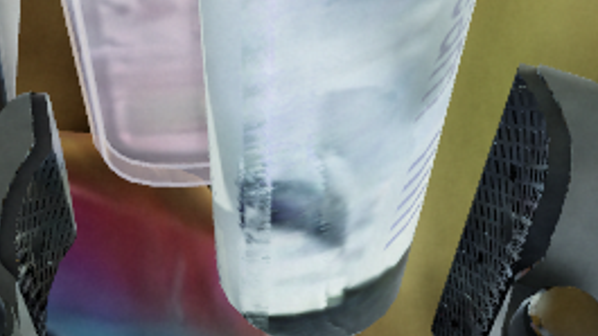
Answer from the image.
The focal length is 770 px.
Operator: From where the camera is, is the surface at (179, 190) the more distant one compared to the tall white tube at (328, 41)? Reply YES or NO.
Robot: YES
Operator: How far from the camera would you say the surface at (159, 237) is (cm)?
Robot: 21.8 cm
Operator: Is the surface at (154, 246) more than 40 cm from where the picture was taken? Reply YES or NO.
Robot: NO
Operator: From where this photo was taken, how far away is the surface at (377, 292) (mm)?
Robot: 198 mm
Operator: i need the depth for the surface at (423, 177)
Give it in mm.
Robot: 175 mm
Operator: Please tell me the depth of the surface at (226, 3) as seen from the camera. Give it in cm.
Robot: 13.7 cm
